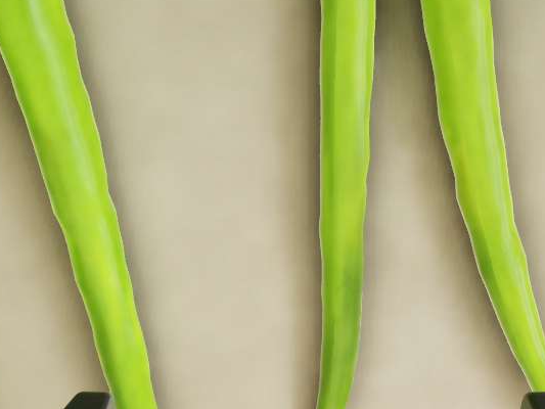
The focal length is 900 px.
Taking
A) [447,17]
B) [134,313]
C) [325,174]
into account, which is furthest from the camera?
[134,313]

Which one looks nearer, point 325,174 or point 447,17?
point 447,17

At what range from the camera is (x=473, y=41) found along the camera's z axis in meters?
0.211

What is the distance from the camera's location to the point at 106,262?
24.0 centimetres

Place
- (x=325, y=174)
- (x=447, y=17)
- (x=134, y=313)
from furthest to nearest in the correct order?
(x=134, y=313)
(x=325, y=174)
(x=447, y=17)

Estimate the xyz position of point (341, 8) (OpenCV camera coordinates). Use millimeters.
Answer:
(16, -46, 210)

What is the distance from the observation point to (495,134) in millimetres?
226

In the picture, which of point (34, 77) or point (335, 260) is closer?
point (34, 77)

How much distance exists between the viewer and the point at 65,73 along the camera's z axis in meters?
0.217

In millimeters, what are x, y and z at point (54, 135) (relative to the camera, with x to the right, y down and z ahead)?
(-53, -17, 221)

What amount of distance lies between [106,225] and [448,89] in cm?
9.4

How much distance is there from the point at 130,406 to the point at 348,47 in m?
0.123

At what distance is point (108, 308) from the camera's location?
0.246 m

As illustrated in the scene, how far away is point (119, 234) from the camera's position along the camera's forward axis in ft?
0.796

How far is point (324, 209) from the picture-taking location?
0.776 feet

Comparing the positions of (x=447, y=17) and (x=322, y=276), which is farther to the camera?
(x=322, y=276)

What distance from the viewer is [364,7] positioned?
0.210 m

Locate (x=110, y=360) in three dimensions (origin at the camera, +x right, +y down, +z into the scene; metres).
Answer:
(-0.045, 0.044, 0.254)

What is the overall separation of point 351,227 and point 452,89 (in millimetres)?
45

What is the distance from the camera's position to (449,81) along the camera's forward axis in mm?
218

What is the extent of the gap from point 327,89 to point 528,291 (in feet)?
0.267

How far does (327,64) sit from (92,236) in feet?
0.248
